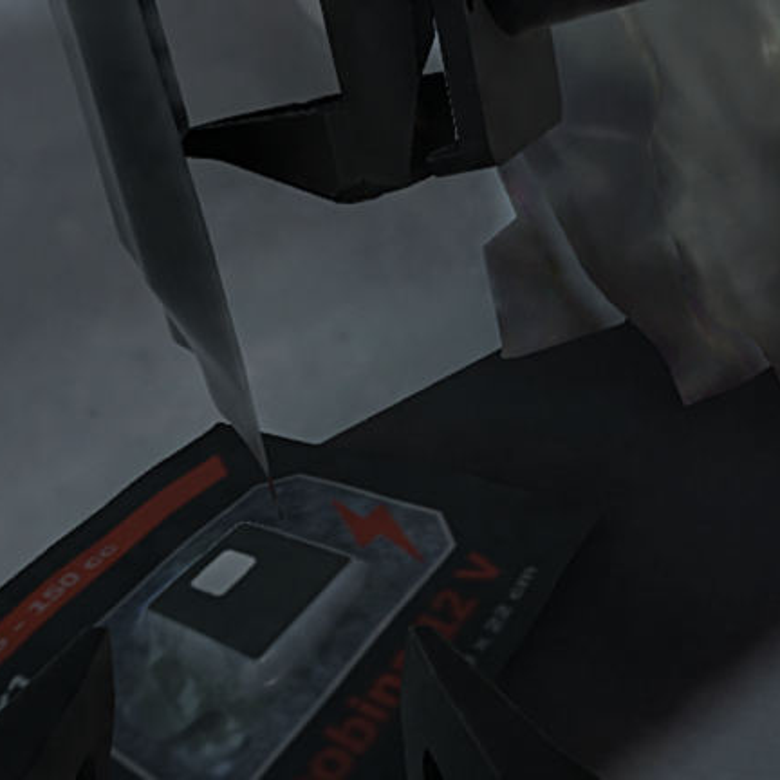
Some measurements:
**Question:** How far is the point at (304,694) from the end effector fingertips?
**Answer:** 19.3 cm

**Question:** How far is the point at (300,522) from the end effector fingertips?
**Answer:** 26.4 cm

**Question:** How far is the point at (596,17) from the end effector fingertips?
**Answer:** 37.9 cm

